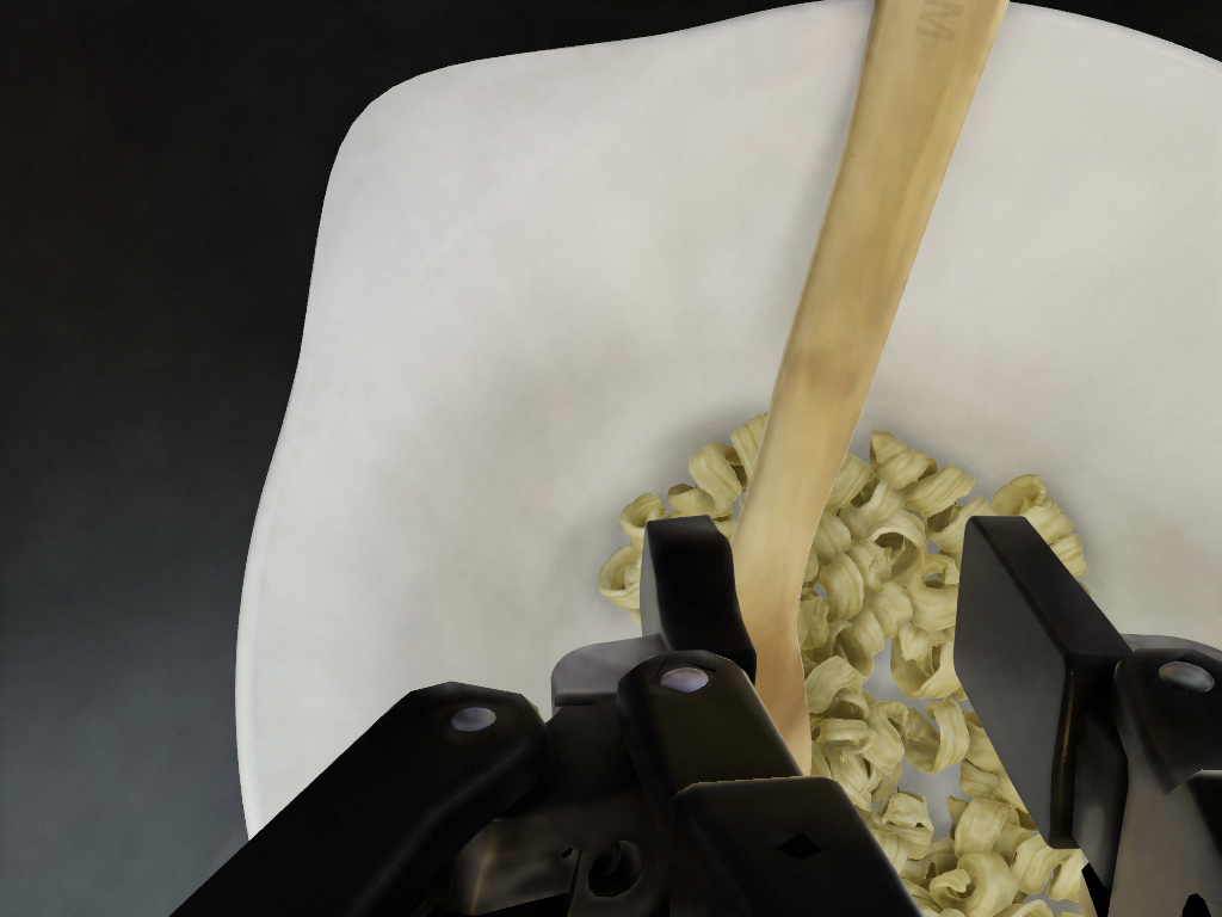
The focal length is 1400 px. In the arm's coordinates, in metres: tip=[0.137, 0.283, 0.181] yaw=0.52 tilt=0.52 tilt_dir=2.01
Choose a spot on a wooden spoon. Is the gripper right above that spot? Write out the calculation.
Wooden spoon: pixel (918, 68)
Where the gripper would land: (632, 640)
Offset right in the picture: about 0.044 m
Offset up in the picture: about 0.109 m
Picture right, in the arm's axes = (cos(yaw), sin(yaw)) = (cos(0.52), sin(0.52)) = (0.868, 0.497)
Picture up, in the arm's axes = (-sin(yaw), cos(yaw)) = (-0.497, 0.868)
Move = offset right * picture right + offset up * picture up = 0.044 * (0.868, 0.497) + 0.109 * (-0.497, 0.868) = (-0.016, 0.116) m
Goal = tip + move = (0.137, 0.283) + (-0.016, 0.116) = (0.121, 0.399) m
Length of the move = sqrt((-0.016)^2 + 0.116^2) = 0.117 m
Lined up (within 0.02 m)? 0.117 >= 0.02, so no
